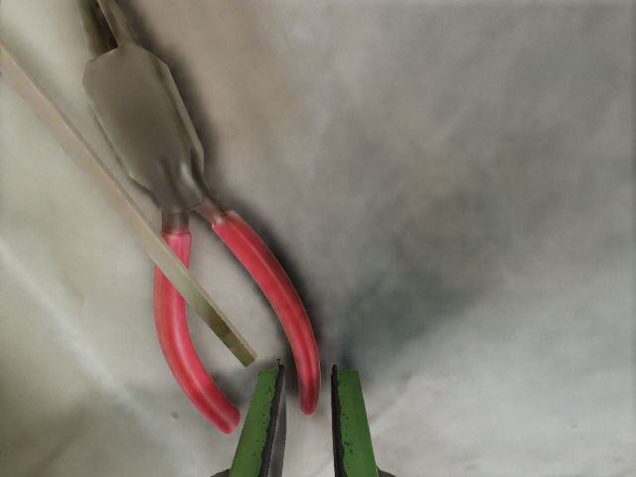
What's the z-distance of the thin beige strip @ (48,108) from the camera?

The camera is 2.0 inches from the thin beige strip @ (48,108).

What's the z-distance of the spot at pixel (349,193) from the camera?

The camera is 2.5 inches from the spot at pixel (349,193).

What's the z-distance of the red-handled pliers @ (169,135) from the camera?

The camera is 2.0 inches from the red-handled pliers @ (169,135).

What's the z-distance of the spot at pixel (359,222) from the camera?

The camera is 2.5 inches from the spot at pixel (359,222).

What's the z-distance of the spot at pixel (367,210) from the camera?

The camera is 2.5 inches from the spot at pixel (367,210).

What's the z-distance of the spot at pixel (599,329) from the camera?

The camera is 2.9 inches from the spot at pixel (599,329).

